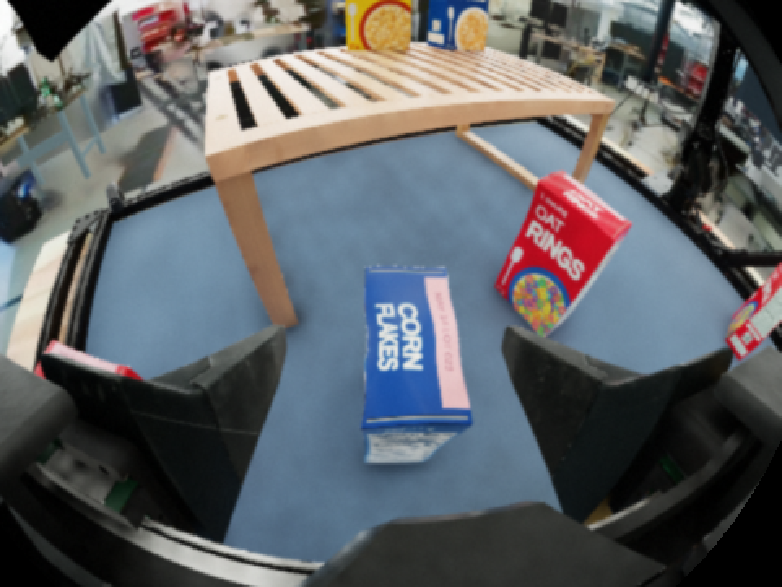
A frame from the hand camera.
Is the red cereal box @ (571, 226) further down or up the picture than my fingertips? Up
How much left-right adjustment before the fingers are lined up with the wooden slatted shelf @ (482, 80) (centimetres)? Right by 8 centimetres
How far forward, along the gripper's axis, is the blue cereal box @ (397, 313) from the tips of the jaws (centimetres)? Around 2 centimetres
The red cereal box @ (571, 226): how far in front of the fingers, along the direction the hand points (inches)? Around 4 inches
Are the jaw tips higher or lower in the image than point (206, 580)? Higher
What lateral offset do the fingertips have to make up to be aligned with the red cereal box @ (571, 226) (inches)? Right by 5 inches
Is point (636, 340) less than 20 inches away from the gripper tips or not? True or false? True
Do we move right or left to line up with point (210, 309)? Left
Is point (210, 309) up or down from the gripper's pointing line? Down
